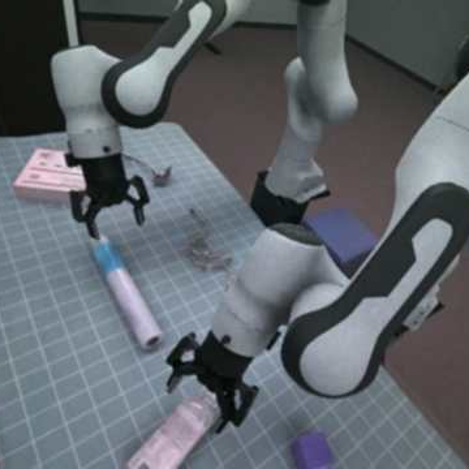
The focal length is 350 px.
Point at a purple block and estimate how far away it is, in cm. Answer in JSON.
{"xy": [312, 446], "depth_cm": 59.5}
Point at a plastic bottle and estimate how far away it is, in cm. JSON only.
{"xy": [185, 420], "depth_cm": 58.2}
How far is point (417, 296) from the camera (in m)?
0.33
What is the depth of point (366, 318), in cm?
33.4
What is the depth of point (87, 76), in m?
0.57
